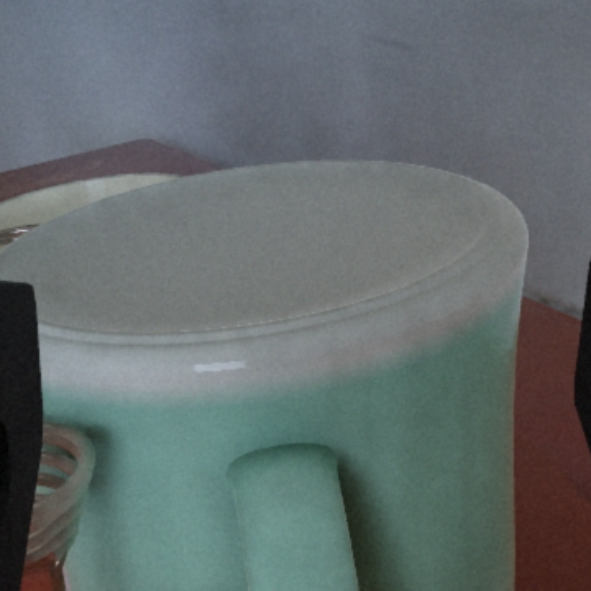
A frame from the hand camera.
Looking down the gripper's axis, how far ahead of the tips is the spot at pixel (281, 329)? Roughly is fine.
Around 5 centimeters forward.

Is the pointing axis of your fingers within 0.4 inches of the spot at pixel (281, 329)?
No.

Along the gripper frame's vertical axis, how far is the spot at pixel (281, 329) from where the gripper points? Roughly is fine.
The gripper should go 2 centimeters down.

